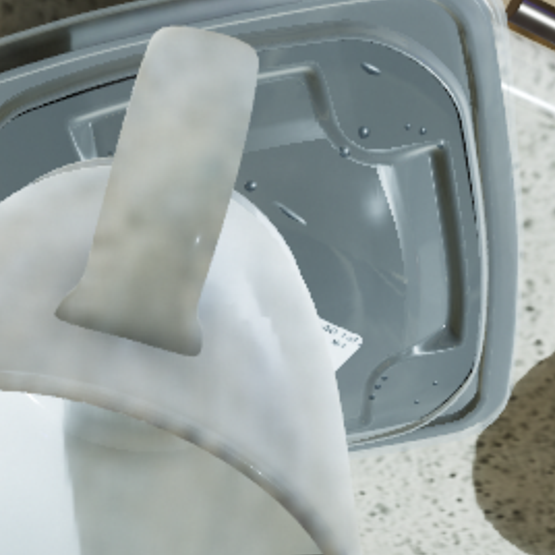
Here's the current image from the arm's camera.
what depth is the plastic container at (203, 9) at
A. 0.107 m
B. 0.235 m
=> B. 0.235 m
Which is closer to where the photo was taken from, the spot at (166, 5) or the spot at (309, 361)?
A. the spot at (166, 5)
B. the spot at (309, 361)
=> B. the spot at (309, 361)
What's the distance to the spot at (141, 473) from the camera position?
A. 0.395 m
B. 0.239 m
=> B. 0.239 m
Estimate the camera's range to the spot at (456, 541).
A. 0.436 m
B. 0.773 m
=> A. 0.436 m
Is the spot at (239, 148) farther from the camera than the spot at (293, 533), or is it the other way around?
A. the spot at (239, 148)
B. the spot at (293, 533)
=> B. the spot at (293, 533)
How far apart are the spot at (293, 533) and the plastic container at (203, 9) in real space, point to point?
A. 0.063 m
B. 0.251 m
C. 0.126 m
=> C. 0.126 m
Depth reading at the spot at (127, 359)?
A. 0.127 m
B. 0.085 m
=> A. 0.127 m
